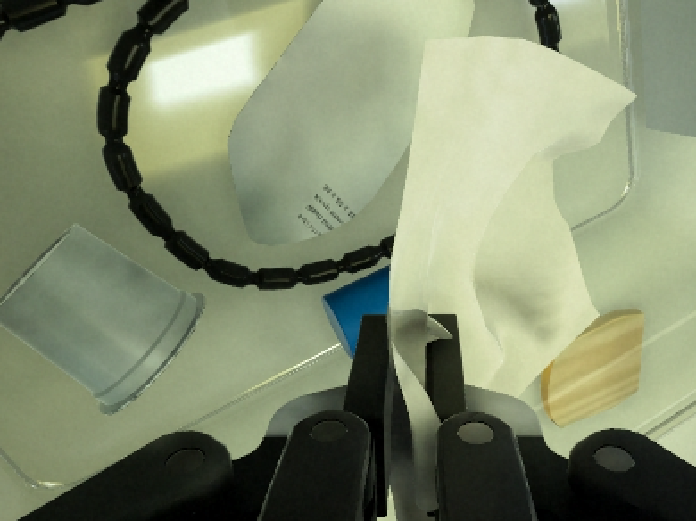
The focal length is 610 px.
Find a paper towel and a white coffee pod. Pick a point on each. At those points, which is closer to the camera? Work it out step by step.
Paper towel: pixel (500, 91), depth ~ 11.5 cm
White coffee pod: pixel (131, 311), depth ~ 18.8 cm
Compare the depths: 11.5 < 18.8
Answer: paper towel
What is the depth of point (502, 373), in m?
0.178
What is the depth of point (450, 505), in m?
0.076
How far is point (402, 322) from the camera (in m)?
0.120
